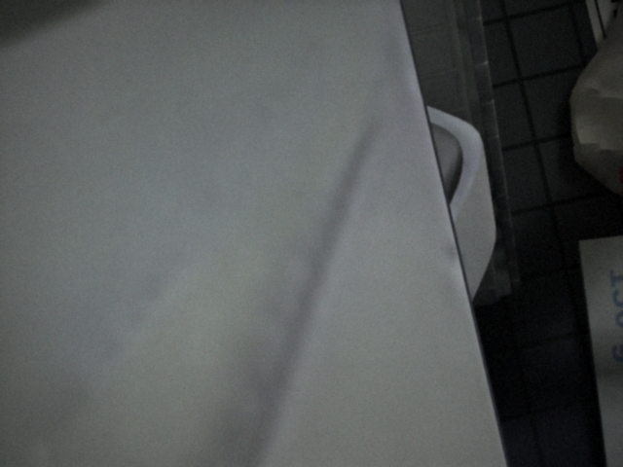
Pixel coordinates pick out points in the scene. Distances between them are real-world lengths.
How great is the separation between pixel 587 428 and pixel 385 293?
3.106 feet

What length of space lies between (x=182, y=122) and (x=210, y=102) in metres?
0.012

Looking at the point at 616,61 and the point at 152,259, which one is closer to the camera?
the point at 152,259

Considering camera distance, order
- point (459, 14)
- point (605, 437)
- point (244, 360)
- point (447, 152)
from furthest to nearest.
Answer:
point (605, 437)
point (459, 14)
point (447, 152)
point (244, 360)

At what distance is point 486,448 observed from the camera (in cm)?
75.7

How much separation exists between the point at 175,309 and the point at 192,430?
4.3cm

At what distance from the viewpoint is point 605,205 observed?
1.724 m

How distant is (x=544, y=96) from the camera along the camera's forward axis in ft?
5.730

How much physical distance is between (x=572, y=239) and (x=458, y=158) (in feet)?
2.807

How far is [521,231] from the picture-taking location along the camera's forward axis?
1.727 m

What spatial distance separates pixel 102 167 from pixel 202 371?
0.081 meters

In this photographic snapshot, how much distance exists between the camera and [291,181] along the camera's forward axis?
78.3 centimetres

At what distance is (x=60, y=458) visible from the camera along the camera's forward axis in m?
0.772

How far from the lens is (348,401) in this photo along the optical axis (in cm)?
76.5

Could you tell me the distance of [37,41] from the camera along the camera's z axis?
0.803m

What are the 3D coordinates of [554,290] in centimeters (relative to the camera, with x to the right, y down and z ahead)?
(18.6, 4.4, 171.5)

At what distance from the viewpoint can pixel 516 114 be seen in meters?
1.746

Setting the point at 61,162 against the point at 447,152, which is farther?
the point at 447,152

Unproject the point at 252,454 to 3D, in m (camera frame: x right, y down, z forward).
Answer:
(-0.020, 0.075, 0.765)

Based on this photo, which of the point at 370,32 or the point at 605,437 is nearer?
the point at 370,32

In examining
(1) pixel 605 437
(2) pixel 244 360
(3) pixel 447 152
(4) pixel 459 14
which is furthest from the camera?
(1) pixel 605 437

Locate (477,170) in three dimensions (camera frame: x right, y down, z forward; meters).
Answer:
(0.066, -0.025, 0.898)

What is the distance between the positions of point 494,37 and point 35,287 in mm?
1020
